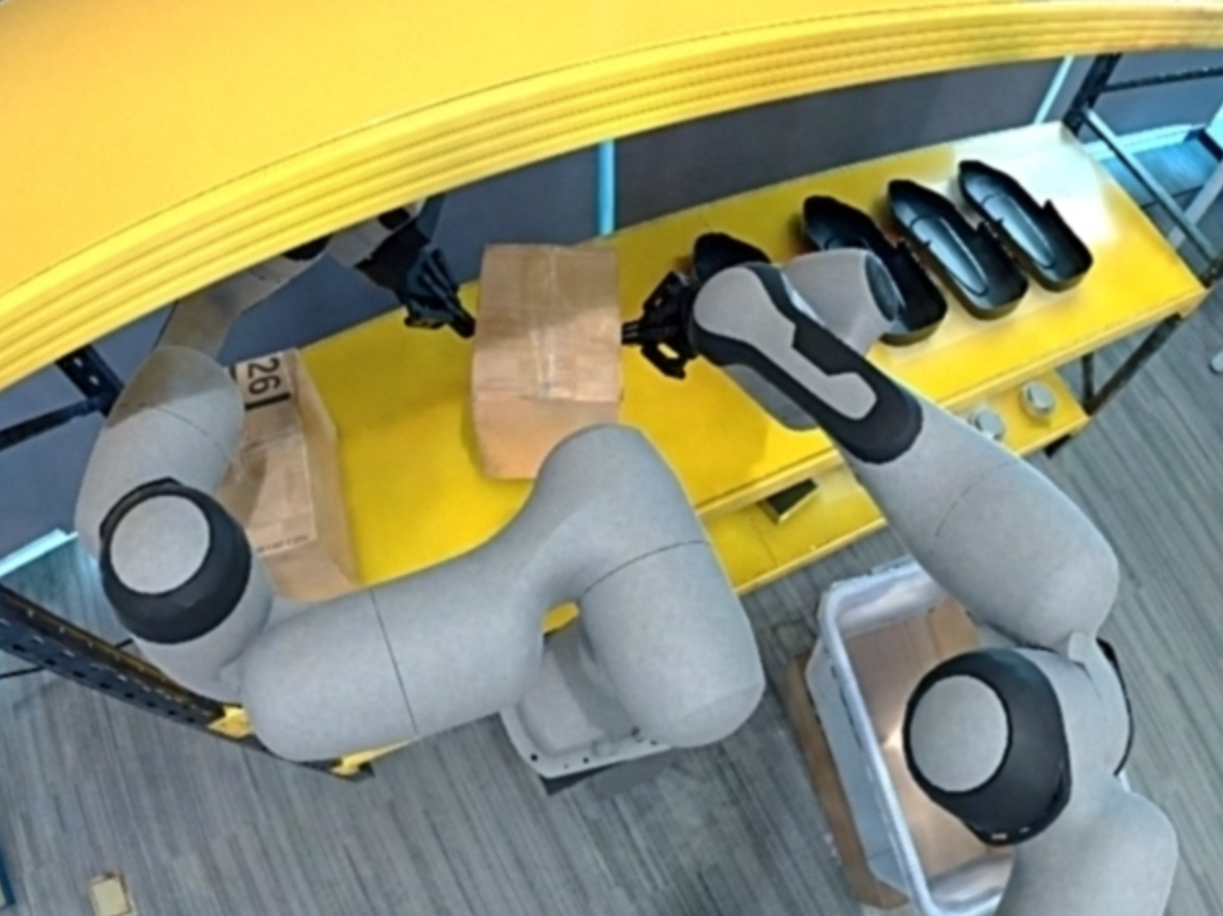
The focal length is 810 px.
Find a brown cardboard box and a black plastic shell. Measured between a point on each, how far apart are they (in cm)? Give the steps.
Brown cardboard box: at (546, 297), depth ≈ 92.4 cm
Black plastic shell: at (927, 209), depth ≈ 129.5 cm
Gap across the image ≈ 69.8 cm
Depth gap = 129.5 − 92.4 = 37.1 cm
Distance = √(gap across the image² + depth gap²) = √(69.8² + 37.1²) = 79.0 cm
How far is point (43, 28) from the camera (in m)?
0.44
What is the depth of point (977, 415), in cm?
172.3
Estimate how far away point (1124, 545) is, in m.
1.90
